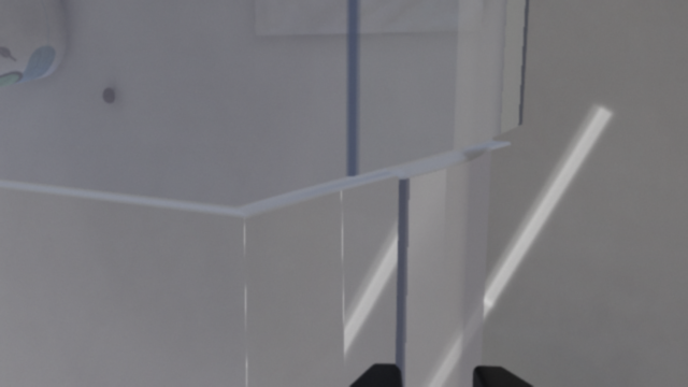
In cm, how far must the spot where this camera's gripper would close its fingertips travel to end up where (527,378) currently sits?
20.8

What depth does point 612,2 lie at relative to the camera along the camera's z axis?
256 mm

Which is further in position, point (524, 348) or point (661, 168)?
point (524, 348)

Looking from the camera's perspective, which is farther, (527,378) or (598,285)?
(527,378)

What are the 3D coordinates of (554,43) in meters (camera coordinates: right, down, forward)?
(0.078, -0.056, 0.269)

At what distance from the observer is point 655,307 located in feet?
0.89

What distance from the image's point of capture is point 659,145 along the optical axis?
10.15 inches

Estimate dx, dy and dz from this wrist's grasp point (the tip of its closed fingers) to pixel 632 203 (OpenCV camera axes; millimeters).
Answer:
(94, -27, 158)

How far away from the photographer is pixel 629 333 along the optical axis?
276mm

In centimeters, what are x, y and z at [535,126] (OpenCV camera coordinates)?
(7.4, -2.6, 27.8)

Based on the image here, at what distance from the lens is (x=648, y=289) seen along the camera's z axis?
0.27m

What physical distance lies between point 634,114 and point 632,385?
0.344ft

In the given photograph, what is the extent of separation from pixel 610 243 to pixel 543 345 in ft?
0.17

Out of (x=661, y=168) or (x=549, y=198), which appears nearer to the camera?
(x=661, y=168)

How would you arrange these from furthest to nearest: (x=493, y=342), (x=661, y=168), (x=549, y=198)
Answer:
(x=493, y=342), (x=549, y=198), (x=661, y=168)

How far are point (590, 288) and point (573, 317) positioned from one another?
14 mm

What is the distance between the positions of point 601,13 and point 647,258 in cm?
9.1

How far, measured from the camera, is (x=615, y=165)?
0.874 feet

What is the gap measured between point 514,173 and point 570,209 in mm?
25

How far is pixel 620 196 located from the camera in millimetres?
268

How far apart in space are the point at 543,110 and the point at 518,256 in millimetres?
60

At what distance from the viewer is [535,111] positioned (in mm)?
277

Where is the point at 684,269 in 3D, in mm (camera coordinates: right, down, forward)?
(123, 28, 262)

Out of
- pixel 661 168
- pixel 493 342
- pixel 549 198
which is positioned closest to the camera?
pixel 661 168

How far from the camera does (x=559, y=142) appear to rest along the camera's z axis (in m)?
0.28

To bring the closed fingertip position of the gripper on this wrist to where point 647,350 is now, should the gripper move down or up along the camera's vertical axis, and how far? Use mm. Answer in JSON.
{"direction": "down", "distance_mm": 29}
